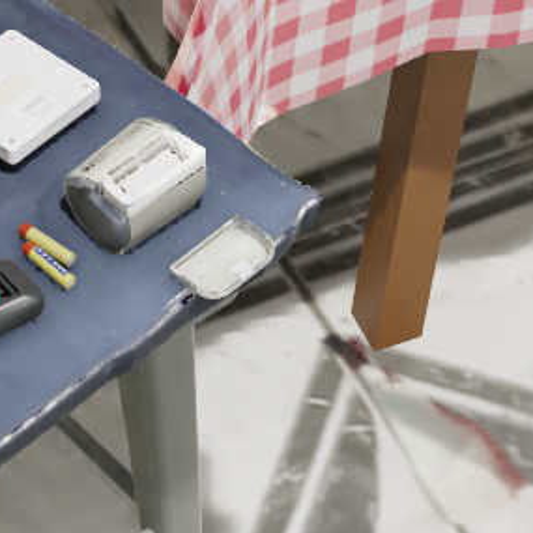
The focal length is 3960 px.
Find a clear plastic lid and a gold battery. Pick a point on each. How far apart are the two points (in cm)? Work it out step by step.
Clear plastic lid: at (210, 266), depth ≈ 253.2 cm
Gold battery: at (28, 230), depth ≈ 254.8 cm
Difference across the image ≈ 11.8 cm
Depth difference = 254.8 - 253.2 = 1.6 cm
Total distance = √(difference across the image² + depth difference²) = √(11.8² + 1.6²) = 11.9 cm
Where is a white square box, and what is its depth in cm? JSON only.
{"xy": [19, 86], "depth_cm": 260.8}
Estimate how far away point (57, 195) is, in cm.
258.0
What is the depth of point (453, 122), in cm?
304.9
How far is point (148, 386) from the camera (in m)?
2.71
